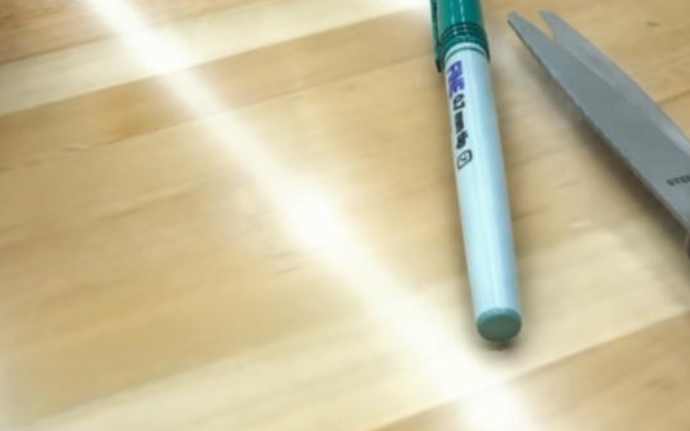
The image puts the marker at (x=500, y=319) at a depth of 16.1 cm.
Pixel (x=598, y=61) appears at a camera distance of 22.2 cm.
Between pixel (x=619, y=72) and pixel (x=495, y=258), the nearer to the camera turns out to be pixel (x=495, y=258).
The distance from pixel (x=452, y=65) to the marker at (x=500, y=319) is 8.1 cm.
